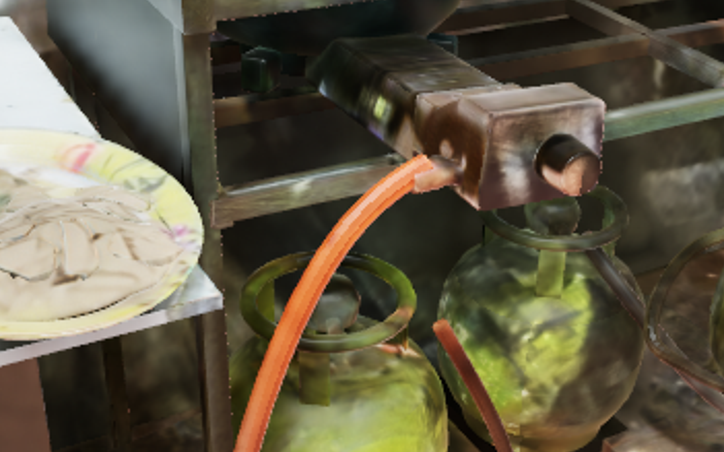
Prompt: please estimate depth for the orange gas hose at x=256, y=426
No need to be exact.
Response: about 0.74 metres

Prompt: Out of the burner knob at x=566, y=159 and the spot at x=566, y=347, which one is the farther away?
Response: the spot at x=566, y=347

Prompt: Quick one: the meat slice at x=77, y=232 nearer the lens than the spot at x=60, y=370?
Response: yes

Prompt: Does the spot at x=267, y=287 fall at a range of less than 0.9 metres from the camera?
Response: no

